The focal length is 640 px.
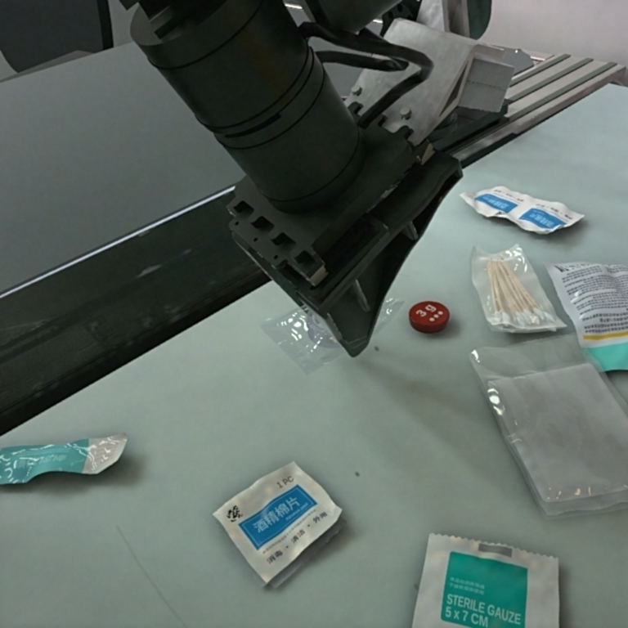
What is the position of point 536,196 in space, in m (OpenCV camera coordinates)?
(0.188, -0.100, 0.542)

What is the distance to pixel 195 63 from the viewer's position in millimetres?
237

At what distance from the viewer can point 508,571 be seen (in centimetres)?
28.8

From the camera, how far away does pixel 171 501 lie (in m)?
0.34

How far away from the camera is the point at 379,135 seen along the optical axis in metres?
0.31

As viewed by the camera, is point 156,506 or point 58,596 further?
point 156,506

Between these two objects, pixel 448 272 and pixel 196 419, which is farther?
pixel 448 272

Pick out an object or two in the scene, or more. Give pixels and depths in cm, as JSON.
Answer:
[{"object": "white gauze packet", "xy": [586, 427], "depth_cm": 34.1}, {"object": "small teal white packet", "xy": [69, 458], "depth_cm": 35.9}]

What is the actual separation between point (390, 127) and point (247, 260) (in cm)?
21.1

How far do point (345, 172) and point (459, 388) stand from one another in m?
0.16

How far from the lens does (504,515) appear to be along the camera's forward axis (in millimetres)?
314

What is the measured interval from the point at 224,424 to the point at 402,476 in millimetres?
109

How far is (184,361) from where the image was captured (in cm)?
42.3

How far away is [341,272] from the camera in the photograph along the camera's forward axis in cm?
30.2

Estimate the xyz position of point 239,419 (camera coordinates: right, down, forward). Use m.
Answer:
(-0.044, 0.063, 0.379)

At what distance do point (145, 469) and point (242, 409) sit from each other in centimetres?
6.6

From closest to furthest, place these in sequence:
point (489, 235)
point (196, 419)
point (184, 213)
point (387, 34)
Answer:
point (387, 34) → point (196, 419) → point (489, 235) → point (184, 213)

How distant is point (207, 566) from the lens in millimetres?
308
